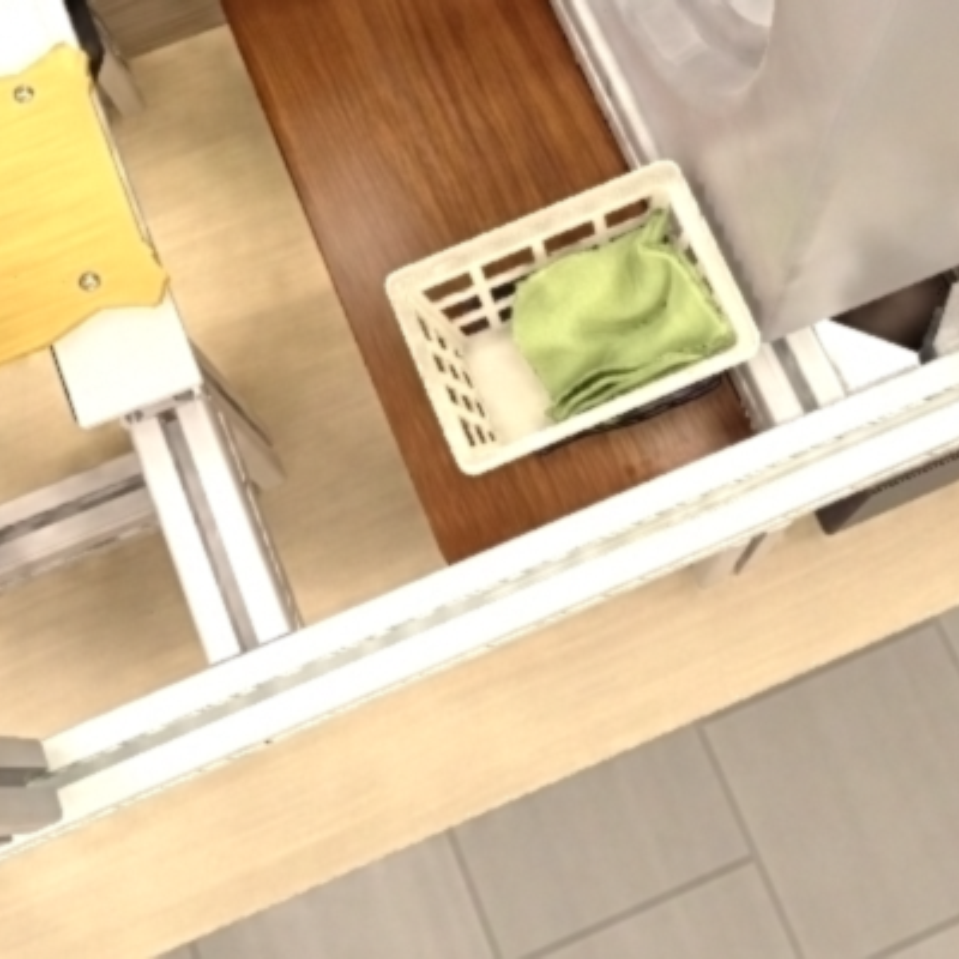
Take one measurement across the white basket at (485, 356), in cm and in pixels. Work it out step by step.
Real size ~ 14.6 cm
Edges: (422, 378), (721, 252)
Size in the image = sqrt((721 - 422)**2 + (378 - 252)**2) = 324 px
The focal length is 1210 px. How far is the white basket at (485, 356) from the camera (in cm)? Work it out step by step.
Distance = focal length * real size / size in the image = 1210 * 14.6 / 324 = 54.5 cm
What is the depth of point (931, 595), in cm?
70.7
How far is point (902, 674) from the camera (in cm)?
140.3
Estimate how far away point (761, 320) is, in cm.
54.7
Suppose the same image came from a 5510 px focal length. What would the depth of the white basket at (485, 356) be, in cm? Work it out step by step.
Distance = focal length * real size / size in the image = 5510 * 14.6 / 324 = 248.3 cm
